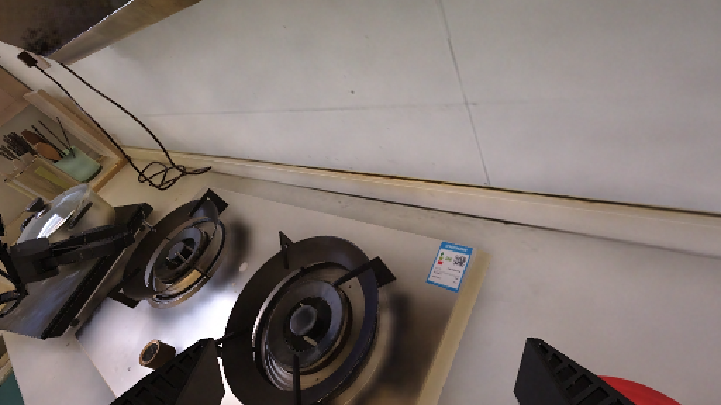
<question>Estimate how far from the lens the black pot support located at [373, 277] is.</question>
<answer>17.6 in</answer>
<question>Say which is more distant from the camera: the wooden tray located at [51, 106] or the burner ring located at [280, 349].</question>
<answer>the wooden tray</answer>
<question>Does the cookware located at [47, 225] lie beyond 50 in of the camera?</question>
<answer>no</answer>
<question>Can you tell me which is farther away, the point at [256, 281] or the point at [699, 326]?</question>
<answer>the point at [256, 281]</answer>
<question>Tell me the distance between the camera and the point at [554, 152].</question>
<answer>14.6 in</answer>
